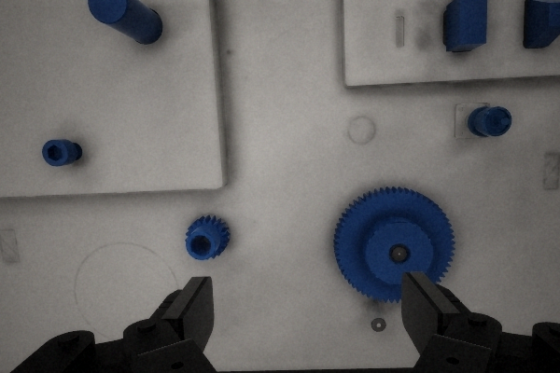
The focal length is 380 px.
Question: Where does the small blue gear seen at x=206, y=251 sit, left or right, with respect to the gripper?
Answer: left

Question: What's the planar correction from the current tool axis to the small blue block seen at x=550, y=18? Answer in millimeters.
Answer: 106 right, 113 up

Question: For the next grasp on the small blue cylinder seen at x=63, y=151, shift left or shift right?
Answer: left

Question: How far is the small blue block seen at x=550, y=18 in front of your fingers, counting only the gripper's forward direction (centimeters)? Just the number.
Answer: 3.3

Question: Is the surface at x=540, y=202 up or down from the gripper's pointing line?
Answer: up

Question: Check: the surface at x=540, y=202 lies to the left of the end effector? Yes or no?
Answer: No

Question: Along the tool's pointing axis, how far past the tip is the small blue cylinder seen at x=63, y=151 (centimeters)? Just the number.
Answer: 3.5

